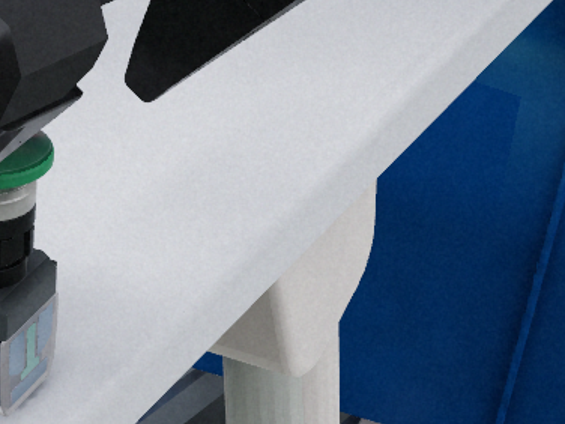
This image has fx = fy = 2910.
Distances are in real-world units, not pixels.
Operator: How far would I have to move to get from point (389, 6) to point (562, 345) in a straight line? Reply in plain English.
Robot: Straight-line distance, point (389, 6) to point (562, 345): 54.8 cm.
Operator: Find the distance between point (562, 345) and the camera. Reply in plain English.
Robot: The photo places point (562, 345) at a depth of 166.1 cm.
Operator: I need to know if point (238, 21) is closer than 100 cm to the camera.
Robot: Yes.
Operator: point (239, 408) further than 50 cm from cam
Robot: Yes.
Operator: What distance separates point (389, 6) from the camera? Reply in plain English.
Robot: The distance from the camera to point (389, 6) is 115.0 cm.
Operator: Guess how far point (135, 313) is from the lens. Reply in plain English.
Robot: The camera sees point (135, 313) at a depth of 92.7 cm.
